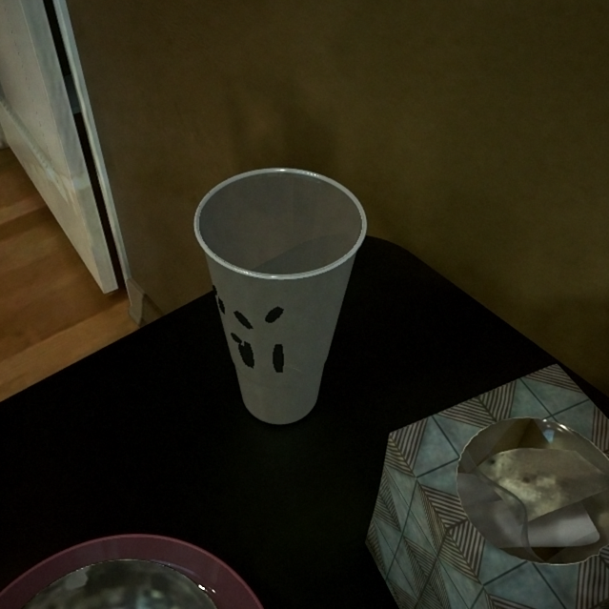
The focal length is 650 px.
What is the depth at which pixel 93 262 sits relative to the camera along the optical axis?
1.46m

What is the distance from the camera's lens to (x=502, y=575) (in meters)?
0.28

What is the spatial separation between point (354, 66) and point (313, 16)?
0.200 feet

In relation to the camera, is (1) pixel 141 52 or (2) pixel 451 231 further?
(1) pixel 141 52

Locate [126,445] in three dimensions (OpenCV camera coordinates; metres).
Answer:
(-0.128, 0.101, 0.468)

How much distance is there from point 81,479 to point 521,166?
0.38m

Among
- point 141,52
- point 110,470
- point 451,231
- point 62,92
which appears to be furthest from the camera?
point 62,92

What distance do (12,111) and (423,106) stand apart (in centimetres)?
144.9

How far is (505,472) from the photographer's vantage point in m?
0.34

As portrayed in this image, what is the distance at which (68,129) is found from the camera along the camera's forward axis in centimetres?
121.6

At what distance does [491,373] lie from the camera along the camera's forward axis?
520 millimetres

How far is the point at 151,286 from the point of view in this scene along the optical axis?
134.9cm

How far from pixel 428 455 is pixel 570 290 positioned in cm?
23.2

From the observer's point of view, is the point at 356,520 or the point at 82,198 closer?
the point at 356,520

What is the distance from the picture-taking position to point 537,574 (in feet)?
0.92

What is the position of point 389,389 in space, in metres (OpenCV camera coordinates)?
(0.066, 0.066, 0.507)

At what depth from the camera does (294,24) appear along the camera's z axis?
1.964 ft
